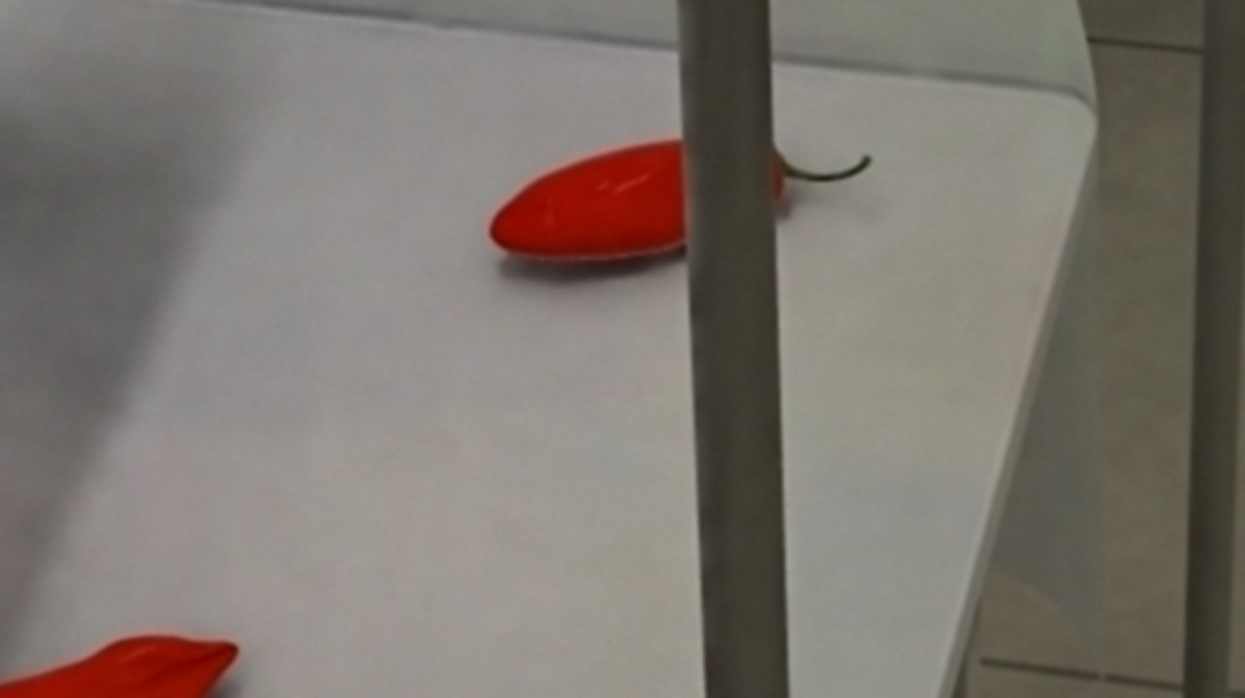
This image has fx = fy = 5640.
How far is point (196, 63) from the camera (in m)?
2.479
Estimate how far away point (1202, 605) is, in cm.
264.4
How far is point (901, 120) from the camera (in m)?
2.413
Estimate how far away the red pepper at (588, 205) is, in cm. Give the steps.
True span ≈ 4.1 cm
Endpoints: (582, 161), (596, 259)
Apparent span = √((596 - 582)² + (259 - 161)²) = 99 px
Distance = focal length · true span / apparent span = 5640 · 4.1 / 99 = 233.6 cm
